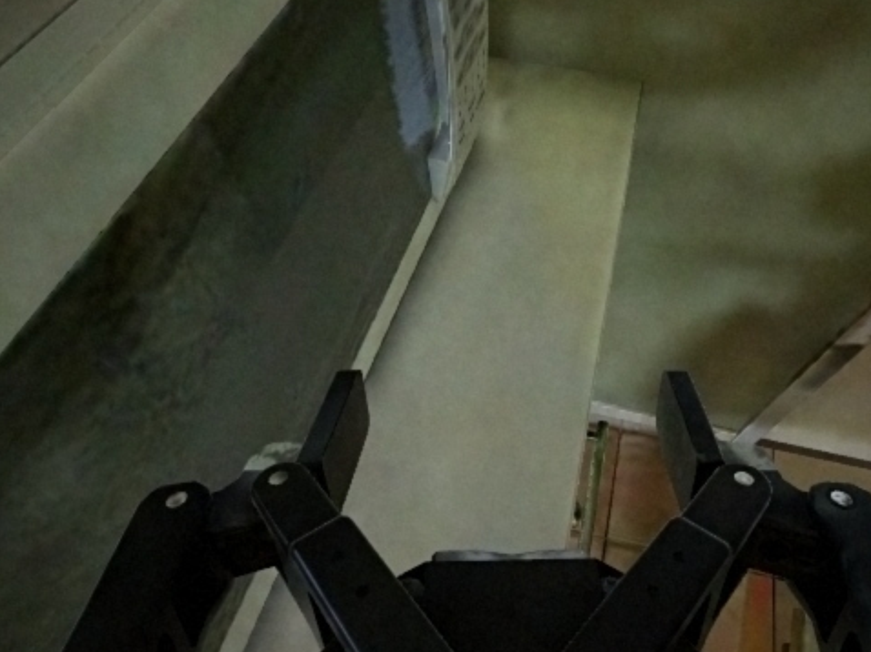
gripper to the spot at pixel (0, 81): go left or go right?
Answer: left
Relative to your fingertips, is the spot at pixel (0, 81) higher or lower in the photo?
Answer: higher
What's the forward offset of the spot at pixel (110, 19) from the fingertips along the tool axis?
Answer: 4.2 cm
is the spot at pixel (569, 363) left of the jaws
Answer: no
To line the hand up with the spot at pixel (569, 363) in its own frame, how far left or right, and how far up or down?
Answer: 3.9 cm to the right / 15.7 cm down
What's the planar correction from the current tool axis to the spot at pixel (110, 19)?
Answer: 11.7 cm to the left / 9.5 cm up
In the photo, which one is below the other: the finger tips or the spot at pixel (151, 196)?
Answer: the finger tips
